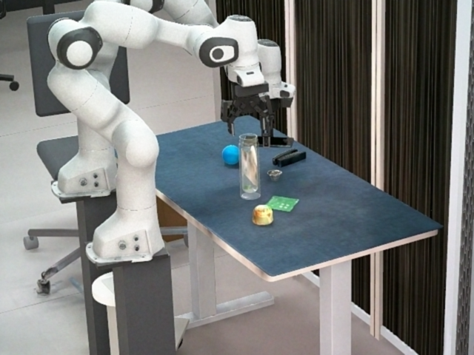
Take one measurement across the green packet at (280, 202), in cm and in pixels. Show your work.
Actual span ~ 8.2 cm
Endpoints: (268, 201), (294, 205)
Span in pixels = sqrt((294 - 268)**2 + (205 - 201)**2) = 26 px
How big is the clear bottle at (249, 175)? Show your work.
Actual span ~ 20.8 cm
Endpoints: (248, 133), (250, 199)
Span in pixels = sqrt((250 - 248)**2 + (199 - 133)**2) = 66 px
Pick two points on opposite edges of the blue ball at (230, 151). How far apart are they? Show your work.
Actual span ~ 6.0 cm
Endpoints: (230, 145), (230, 164)
Span in pixels = 164 - 145 = 19 px
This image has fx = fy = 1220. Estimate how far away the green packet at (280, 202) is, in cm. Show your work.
Distance from the camera = focal length * actual span / span in pixels = 1220 * 8.2 / 26 = 384.8 cm
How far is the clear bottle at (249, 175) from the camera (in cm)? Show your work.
Distance from the camera = focal length * actual span / span in pixels = 1220 * 20.8 / 66 = 384.5 cm
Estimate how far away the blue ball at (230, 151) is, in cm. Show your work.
Distance from the camera = focal length * actual span / span in pixels = 1220 * 6.0 / 19 = 385.3 cm
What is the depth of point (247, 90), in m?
3.365
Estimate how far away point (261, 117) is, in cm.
349.3
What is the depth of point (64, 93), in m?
3.231
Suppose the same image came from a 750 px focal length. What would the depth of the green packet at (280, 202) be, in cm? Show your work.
Distance from the camera = focal length * actual span / span in pixels = 750 * 8.2 / 26 = 236.5 cm
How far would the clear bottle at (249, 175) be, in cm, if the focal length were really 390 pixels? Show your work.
Distance from the camera = focal length * actual span / span in pixels = 390 * 20.8 / 66 = 122.9 cm
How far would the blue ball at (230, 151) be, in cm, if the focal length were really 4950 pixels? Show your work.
Distance from the camera = focal length * actual span / span in pixels = 4950 * 6.0 / 19 = 1563.2 cm
